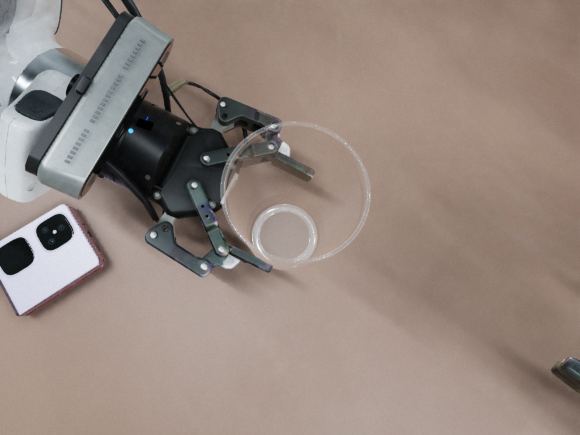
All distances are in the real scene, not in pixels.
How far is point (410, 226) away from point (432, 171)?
2.67 inches

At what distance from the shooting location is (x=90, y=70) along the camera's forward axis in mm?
216

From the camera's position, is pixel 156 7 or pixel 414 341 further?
pixel 156 7

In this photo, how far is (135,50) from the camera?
0.223 m

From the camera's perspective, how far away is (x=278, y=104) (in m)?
0.404

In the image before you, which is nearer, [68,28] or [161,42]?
[161,42]

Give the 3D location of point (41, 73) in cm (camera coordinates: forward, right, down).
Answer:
(25.1, -17.3, -10.0)

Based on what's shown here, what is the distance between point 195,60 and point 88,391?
1.177 feet

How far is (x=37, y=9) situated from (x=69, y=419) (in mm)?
337

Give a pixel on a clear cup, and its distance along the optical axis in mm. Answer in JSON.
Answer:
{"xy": [311, 207], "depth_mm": 358}

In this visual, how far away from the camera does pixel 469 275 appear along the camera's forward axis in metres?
0.367

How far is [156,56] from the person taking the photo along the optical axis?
228 mm

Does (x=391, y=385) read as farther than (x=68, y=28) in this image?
No

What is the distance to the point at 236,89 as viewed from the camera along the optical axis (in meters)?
0.407

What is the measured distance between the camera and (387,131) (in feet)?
1.316

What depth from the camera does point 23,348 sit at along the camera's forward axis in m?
0.338

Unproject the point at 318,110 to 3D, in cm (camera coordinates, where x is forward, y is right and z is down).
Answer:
(40.4, 3.1, -12.0)

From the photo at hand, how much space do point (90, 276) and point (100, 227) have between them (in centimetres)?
4.9
